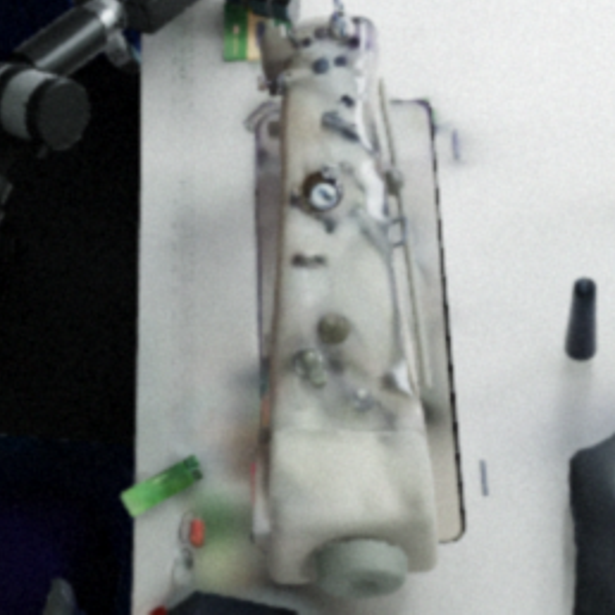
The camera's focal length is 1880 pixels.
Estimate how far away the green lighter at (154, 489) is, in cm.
178.9
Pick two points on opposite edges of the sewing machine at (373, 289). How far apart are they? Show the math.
Real size ≈ 17.8 cm
Edges: (257, 298), (440, 284)
Size in pixels = √((440 − 257)² + (298 − 284)²) = 184 px
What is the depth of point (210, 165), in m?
1.962
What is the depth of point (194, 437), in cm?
180.9
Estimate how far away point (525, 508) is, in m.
1.709
